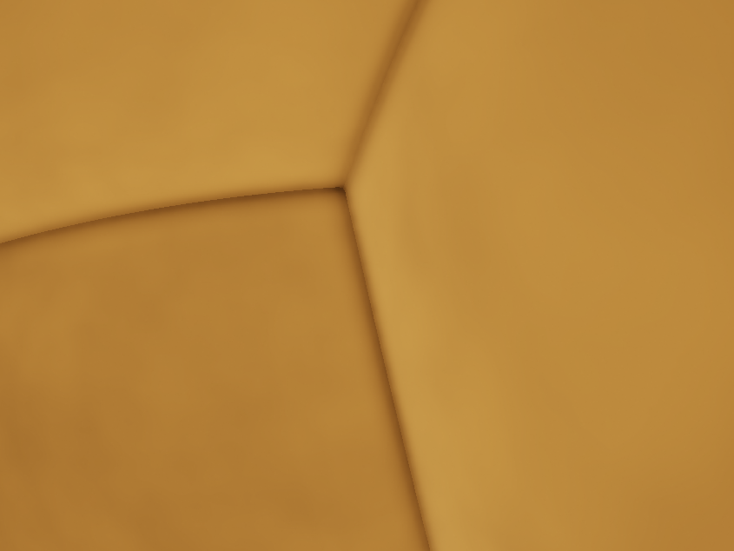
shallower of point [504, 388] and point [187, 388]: point [504, 388]
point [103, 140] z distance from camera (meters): 0.092
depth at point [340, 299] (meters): 0.158
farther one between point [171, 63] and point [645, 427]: point [171, 63]
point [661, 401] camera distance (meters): 0.033
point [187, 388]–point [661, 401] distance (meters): 0.158
